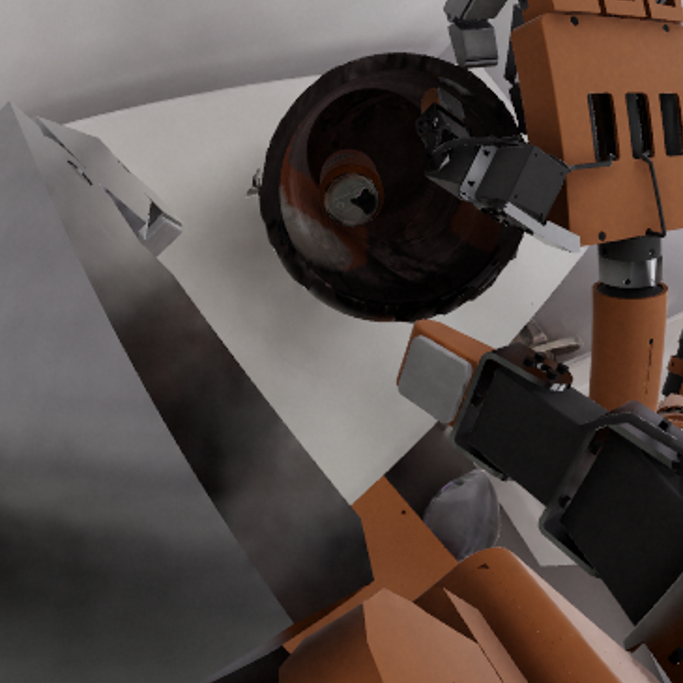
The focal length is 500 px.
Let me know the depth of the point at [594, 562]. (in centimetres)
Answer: 11.9 cm
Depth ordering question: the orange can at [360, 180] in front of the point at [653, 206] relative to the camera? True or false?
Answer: false
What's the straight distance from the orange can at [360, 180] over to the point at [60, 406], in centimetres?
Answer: 47.0 cm
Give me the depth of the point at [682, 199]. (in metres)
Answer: 0.248 m
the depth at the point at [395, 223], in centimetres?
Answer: 53.6 cm
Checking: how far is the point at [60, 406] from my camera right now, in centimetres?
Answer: 2.8 cm
